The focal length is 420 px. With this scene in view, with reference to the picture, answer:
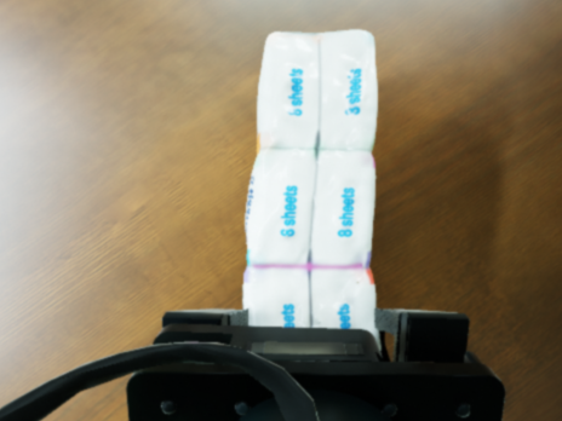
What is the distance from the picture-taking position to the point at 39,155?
0.277 m

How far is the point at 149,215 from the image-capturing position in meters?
0.275

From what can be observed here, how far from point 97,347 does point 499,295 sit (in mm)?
266

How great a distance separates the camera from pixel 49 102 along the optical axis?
0.279m

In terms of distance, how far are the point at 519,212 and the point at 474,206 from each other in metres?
0.030

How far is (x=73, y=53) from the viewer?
0.918ft

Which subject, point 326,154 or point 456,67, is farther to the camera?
point 456,67

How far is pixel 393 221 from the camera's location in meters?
0.273

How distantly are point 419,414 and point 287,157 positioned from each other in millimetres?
114

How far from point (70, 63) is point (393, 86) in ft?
0.697

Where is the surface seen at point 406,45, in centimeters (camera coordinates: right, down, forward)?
(8.4, -11.0, 27.8)

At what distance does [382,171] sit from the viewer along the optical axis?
0.275 meters

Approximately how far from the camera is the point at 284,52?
191mm

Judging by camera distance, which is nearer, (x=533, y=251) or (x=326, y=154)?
(x=326, y=154)

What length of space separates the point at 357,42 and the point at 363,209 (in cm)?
7.5

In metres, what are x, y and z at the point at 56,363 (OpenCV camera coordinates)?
(-0.145, 0.099, 0.272)

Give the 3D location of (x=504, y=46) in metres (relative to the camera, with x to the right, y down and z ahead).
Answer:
(0.150, -0.110, 0.277)

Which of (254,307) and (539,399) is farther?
(539,399)

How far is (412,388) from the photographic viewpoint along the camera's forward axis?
0.357ft

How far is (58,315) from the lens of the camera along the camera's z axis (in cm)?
27.3
